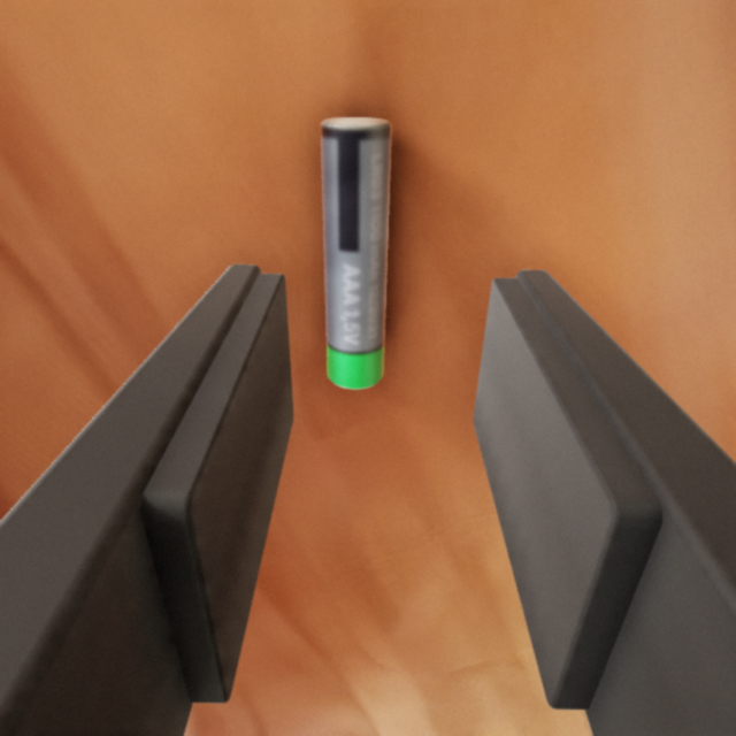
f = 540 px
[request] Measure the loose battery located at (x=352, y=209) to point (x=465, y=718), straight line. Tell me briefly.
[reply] I'd say 16.3 cm.
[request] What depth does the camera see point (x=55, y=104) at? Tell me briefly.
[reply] Maybe 8.2 cm.
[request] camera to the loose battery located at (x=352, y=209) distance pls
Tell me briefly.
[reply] Maybe 8.0 cm.
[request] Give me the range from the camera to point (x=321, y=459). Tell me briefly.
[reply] Depth: 11.7 cm.
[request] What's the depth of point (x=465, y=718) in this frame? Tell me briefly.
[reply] Roughly 16.9 cm.
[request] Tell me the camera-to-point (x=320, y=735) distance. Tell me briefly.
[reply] 17.5 cm from the camera.
